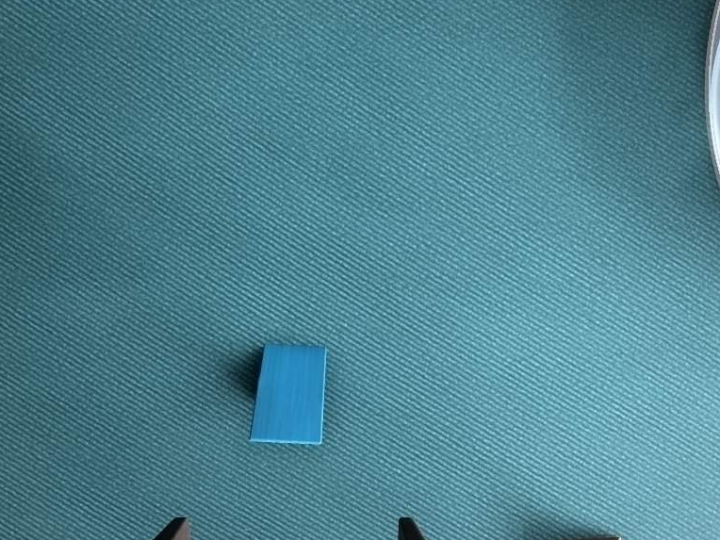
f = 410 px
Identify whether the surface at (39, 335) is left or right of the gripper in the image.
left
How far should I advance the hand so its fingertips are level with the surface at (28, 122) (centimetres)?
10.4 cm
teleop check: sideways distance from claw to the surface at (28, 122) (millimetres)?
122 mm to the left
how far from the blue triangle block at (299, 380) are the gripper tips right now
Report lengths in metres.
0.074 m
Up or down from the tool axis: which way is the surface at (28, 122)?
up
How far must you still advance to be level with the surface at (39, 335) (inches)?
3.4 in
